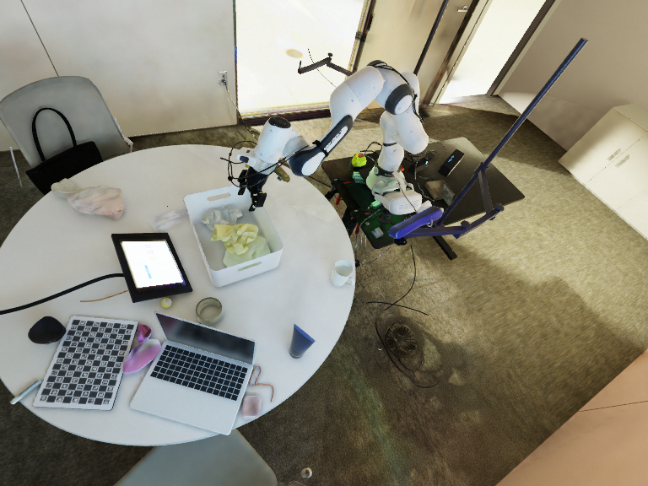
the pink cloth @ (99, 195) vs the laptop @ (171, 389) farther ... pink cloth
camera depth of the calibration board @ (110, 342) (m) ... 1.0
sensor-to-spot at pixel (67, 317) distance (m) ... 1.1
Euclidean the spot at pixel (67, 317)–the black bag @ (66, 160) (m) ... 0.9
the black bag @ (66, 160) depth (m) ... 1.5
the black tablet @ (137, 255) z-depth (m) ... 1.1
